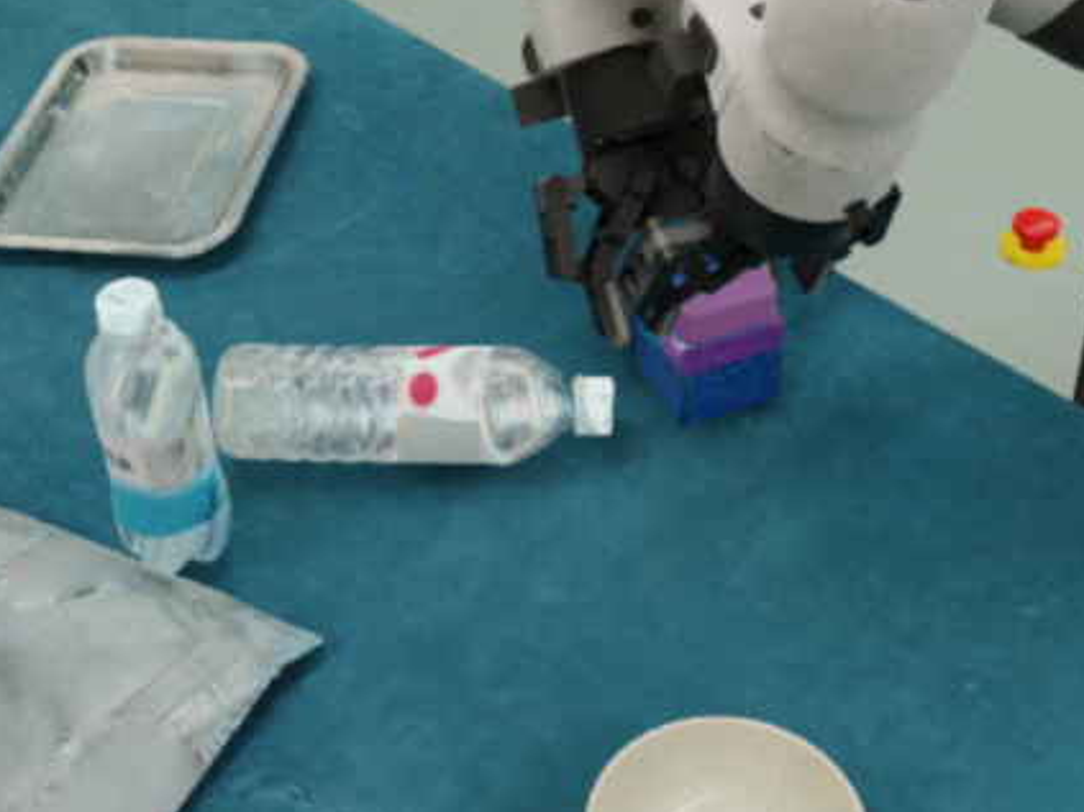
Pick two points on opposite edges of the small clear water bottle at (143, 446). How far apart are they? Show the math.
Actual span ≈ 5.4 cm
Endpoints: (105, 455), (212, 431)
Apparent span = sqrt((212 - 105)^2 + (455 - 431)^2) = 110 px
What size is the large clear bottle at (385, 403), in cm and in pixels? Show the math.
Actual span ≈ 19.5 cm
Endpoints: (213, 402), (573, 406)
Apparent span = sqrt((573 - 213)^2 + (406 - 402)^2) = 360 px
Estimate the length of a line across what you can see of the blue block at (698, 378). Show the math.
Actual span ≈ 8.3 cm
Endpoints: (638, 366), (779, 396)
Apparent span = sqrt((779 - 638)^2 + (396 - 366)^2) = 144 px
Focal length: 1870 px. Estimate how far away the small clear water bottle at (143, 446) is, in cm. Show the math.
Distance = focal length * actual span / apparent span = 1870 * 5.4 / 110 = 91.8 cm
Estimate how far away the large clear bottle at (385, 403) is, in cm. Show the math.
Distance = focal length * actual span / apparent span = 1870 * 19.5 / 360 = 101.3 cm
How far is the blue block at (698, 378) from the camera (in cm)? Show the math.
Distance = focal length * actual span / apparent span = 1870 * 8.3 / 144 = 107.8 cm
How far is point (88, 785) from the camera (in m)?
0.857
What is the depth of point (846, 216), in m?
0.865
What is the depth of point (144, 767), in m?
0.873
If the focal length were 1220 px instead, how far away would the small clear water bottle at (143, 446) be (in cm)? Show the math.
Distance = focal length * actual span / apparent span = 1220 * 5.4 / 110 = 59.9 cm
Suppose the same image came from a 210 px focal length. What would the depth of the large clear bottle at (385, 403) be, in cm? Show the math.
Distance = focal length * actual span / apparent span = 210 * 19.5 / 360 = 11.4 cm
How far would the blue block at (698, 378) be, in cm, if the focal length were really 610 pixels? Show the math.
Distance = focal length * actual span / apparent span = 610 * 8.3 / 144 = 35.2 cm
